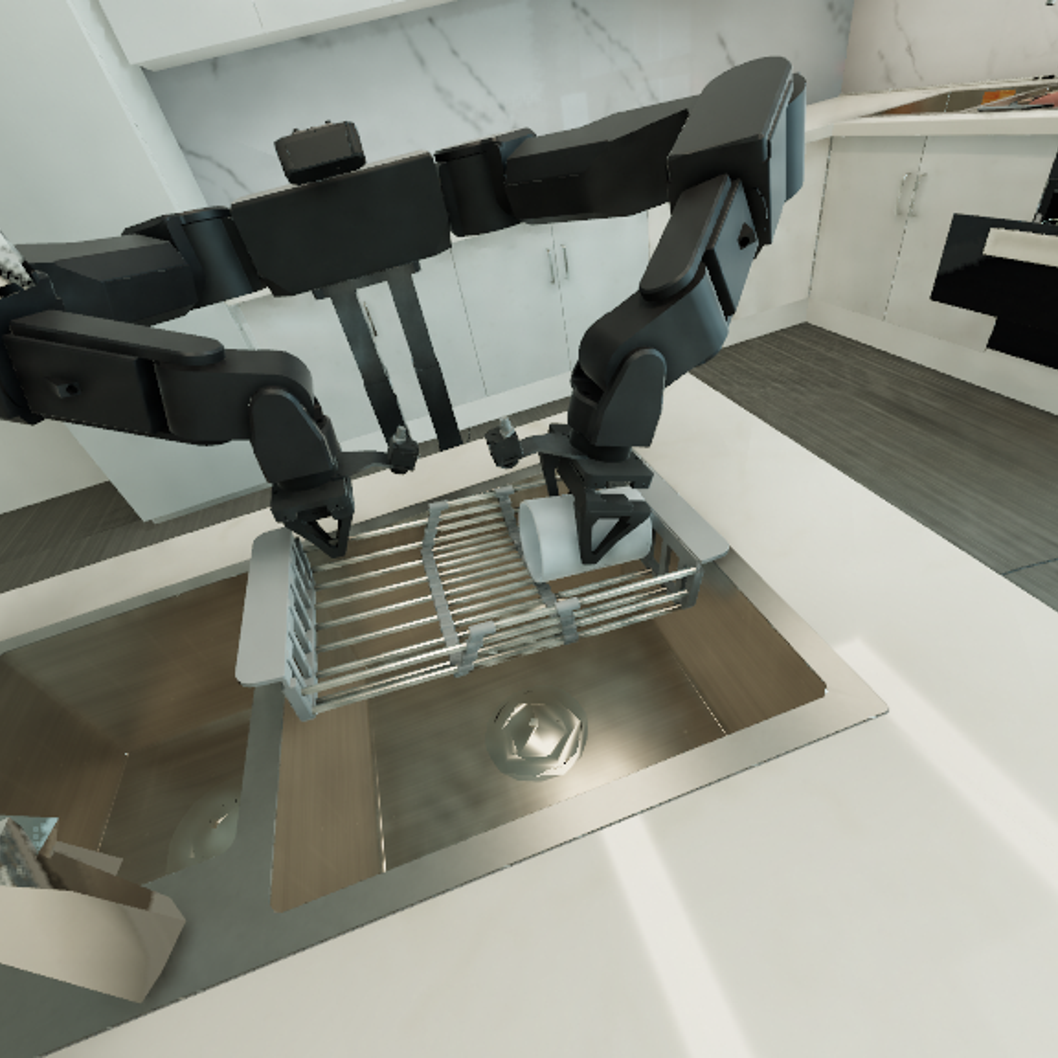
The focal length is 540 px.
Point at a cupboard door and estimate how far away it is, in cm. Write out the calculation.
Pixel: (506, 322)
Endpoints: (468, 319), (559, 296)
Apparent size = √((559 - 468)² + (319 - 296)²) = 94 px
Actual size ≈ 39.3 cm
Distance = focal length × actual size / apparent size = 540 × 39.3 / 94 = 225.8 cm
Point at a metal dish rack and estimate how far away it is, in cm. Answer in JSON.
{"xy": [263, 634], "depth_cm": 42.4}
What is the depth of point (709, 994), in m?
0.257
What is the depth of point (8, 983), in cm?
32.0
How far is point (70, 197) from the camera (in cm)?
162.8
